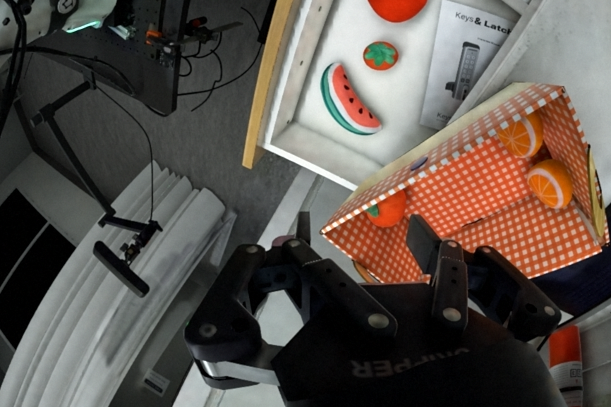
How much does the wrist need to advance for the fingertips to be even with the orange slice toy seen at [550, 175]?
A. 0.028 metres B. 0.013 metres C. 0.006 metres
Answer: A. 0.028 metres
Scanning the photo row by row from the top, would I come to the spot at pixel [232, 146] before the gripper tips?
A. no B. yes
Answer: B. yes
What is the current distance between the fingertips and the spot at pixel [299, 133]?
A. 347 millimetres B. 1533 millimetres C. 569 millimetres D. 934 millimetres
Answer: A. 347 millimetres
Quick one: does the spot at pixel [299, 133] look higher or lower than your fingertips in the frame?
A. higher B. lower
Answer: A. higher
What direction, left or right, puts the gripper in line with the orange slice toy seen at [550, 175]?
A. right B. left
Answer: A. right
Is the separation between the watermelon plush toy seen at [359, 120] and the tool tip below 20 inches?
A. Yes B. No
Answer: A. Yes
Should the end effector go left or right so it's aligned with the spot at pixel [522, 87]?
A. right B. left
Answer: A. right
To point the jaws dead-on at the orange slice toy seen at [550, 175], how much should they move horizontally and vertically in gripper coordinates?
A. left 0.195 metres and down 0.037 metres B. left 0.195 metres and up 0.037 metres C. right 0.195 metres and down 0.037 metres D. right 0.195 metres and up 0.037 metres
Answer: D. right 0.195 metres and up 0.037 metres
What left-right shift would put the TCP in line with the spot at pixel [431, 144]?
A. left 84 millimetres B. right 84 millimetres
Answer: B. right 84 millimetres
